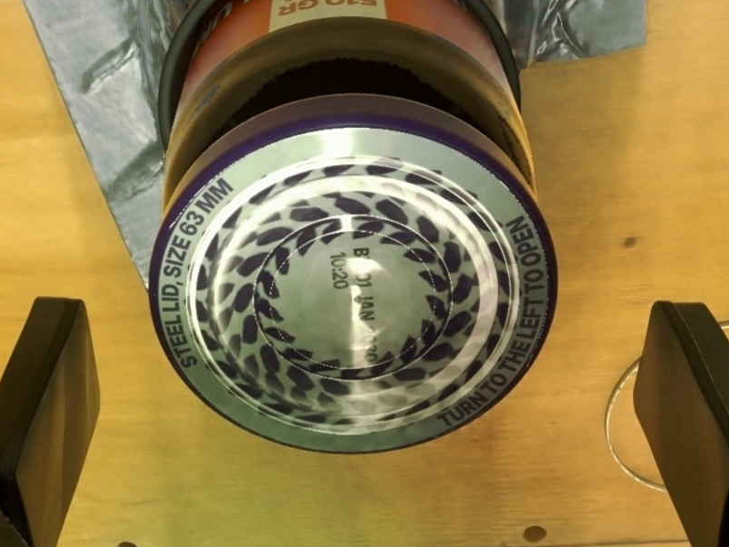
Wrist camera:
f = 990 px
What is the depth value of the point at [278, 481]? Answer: I'd estimate 37.0 cm.
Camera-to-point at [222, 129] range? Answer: 16.1 cm, roughly.
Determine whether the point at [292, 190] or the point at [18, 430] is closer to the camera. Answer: It looks like the point at [18, 430] is nearer.
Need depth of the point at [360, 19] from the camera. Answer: 17.0 cm or so.
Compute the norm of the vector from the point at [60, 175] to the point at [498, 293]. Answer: Looks like 18.0 cm.
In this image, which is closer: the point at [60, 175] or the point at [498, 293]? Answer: That's the point at [498, 293].
